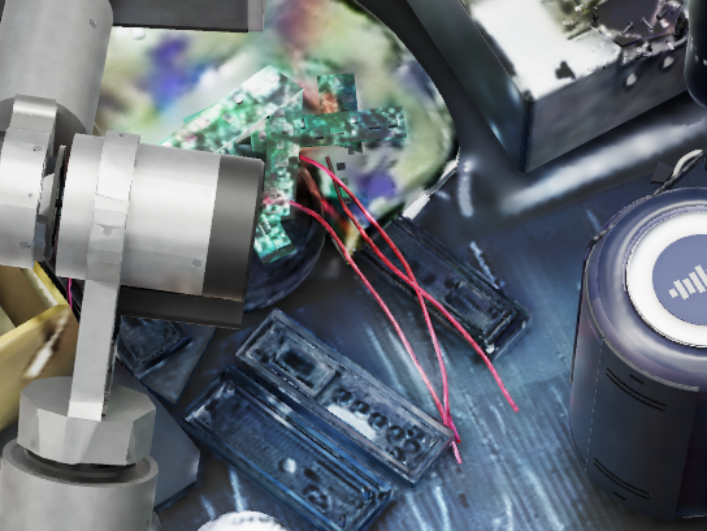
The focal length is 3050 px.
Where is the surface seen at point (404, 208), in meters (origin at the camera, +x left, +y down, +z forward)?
(-0.027, -0.030, 1.604)

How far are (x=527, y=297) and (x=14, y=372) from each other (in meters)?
0.271

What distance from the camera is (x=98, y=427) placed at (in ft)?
3.736

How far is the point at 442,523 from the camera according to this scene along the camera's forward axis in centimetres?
151.9

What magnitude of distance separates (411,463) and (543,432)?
71mm

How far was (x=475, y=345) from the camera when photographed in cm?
155.5

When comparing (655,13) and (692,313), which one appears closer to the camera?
(692,313)

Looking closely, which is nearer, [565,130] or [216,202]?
[216,202]

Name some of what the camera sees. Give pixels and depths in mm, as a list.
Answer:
- circuit board [343,93]: 1633 mm
- black plastic panel [294,372]: 1556 mm
- dark round speaker [679,368]: 1390 mm

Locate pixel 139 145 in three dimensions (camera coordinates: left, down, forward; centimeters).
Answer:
(7.9, -4.5, 113.5)

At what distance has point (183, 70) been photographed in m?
1.644

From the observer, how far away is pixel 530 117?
155.6 centimetres

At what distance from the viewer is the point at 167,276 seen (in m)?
1.127

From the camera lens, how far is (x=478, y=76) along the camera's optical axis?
5.239ft

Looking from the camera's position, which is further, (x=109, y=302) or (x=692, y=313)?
(x=692, y=313)

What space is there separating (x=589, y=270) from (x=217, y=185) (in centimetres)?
34.3

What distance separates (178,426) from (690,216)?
0.951 ft

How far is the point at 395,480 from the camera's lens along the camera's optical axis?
1.531m
